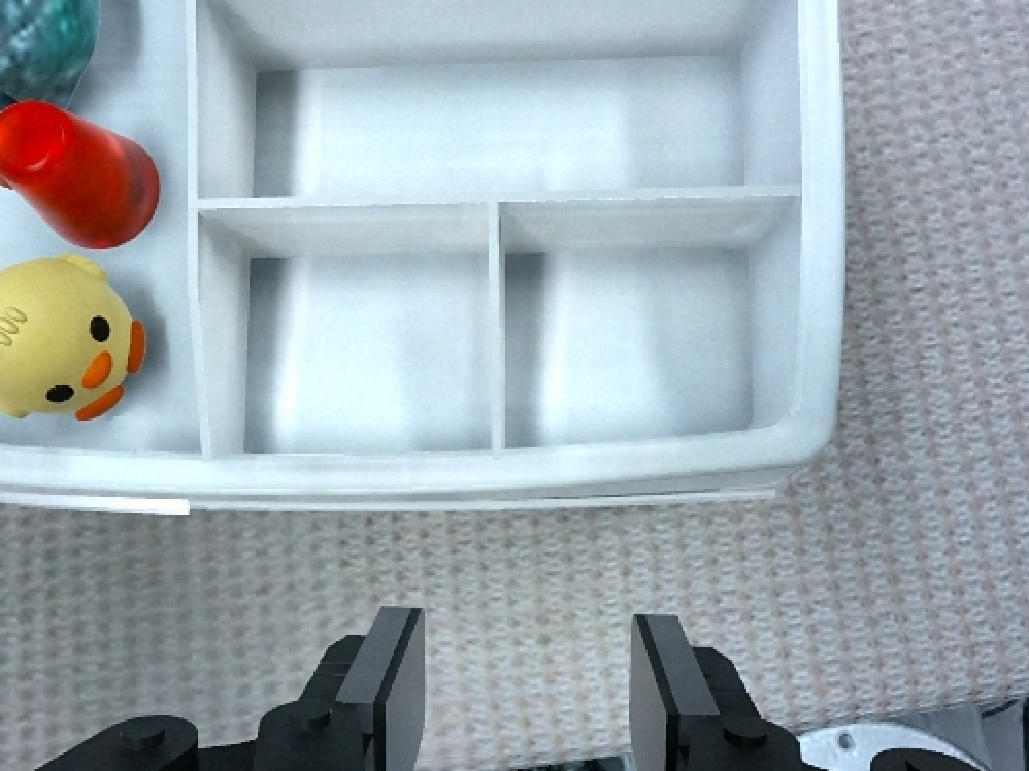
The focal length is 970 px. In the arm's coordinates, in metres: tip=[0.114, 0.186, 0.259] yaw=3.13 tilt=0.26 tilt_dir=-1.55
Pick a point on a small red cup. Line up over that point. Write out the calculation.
Small red cup: at (42, 149)
Going straight down, the gripper lands at: (534, 577)
Offset right in the image ≈ -0.098 m
Offset up in the image ≈ 0.096 m
Image right, in the arm's axes = (cos(yaw), sin(yaw)) = (cos(3.13), sin(3.13)) = (-1.000, 0.012)
Image up, in the arm's axes = (-sin(yaw), cos(yaw)) = (-0.012, -1.000)
Move = offset right * image right + offset up * image up = -0.098 * (-1.000, 0.012) + 0.096 * (-0.012, -1.000) = (0.097, -0.097) m
New position = tip + move = (0.114, 0.186) + (0.097, -0.097) = (0.211, 0.089) m
Length of the move = sqrt(0.097^2 + (-0.097)^2) = 0.137 m
Lined up before the move (within 0.02 m)? 0.137 >= 0.02, so no
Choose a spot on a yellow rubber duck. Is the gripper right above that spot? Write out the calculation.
Yellow rubber duck: at (60, 337)
Going straight down, the gripper lands at: (534, 577)
Offset right in the image ≈ -0.094 m
Offset up in the image ≈ 0.059 m
Image right, in the arm's axes = (cos(yaw), sin(yaw)) = (cos(3.13), sin(3.13)) = (-1.000, 0.012)
Image up, in the arm's axes = (-sin(yaw), cos(yaw)) = (-0.012, -1.000)
Move = offset right * image right + offset up * image up = -0.094 * (-1.000, 0.012) + 0.059 * (-0.012, -1.000) = (0.093, -0.060) m
New position = tip + move = (0.114, 0.186) + (0.093, -0.060) = (0.207, 0.126) m
Length of the move = sqrt(0.093^2 + (-0.060)^2) = 0.111 m
Lined up (within 0.02 m)? 0.111 >= 0.02, so no
